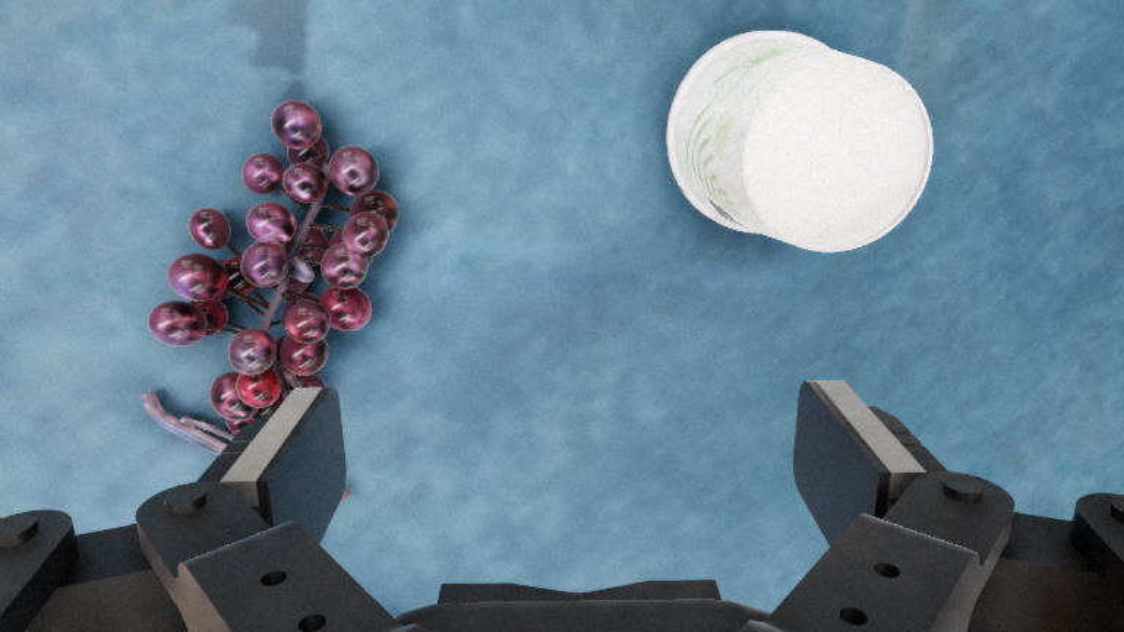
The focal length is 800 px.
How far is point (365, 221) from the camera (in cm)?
28.5
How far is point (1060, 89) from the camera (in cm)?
30.0
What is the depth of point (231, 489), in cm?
10.7
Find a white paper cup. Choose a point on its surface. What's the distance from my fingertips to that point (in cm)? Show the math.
Where the fingertips would meet: at (569, 417), depth ≈ 15.5 cm
White paper cup: at (776, 95), depth ≈ 21.8 cm
Forward = object depth − fingertip depth = 21.8 − 15.5 = 6.3 cm
Right of the fingertips ≈ 5.7 cm
Down from the fingertips ≈ -8.0 cm
Total distance = √(forward² + right² + down²) = √(6.3² + 5.7² + (-8.0)²) = 11.7 cm
